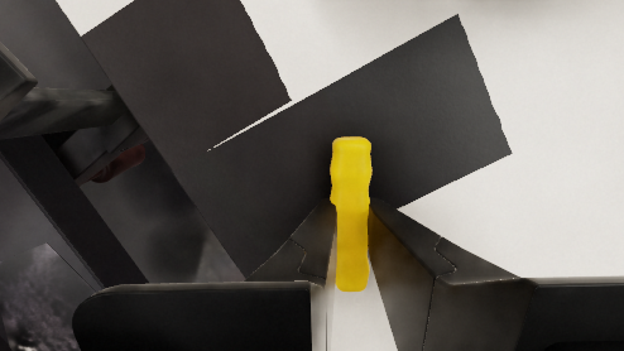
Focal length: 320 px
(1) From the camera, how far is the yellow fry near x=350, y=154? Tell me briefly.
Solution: About 9.6 cm from the camera.
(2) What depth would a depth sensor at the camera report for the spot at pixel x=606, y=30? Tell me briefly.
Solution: Looks like 10.3 cm.
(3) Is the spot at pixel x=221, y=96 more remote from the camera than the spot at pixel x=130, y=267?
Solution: no
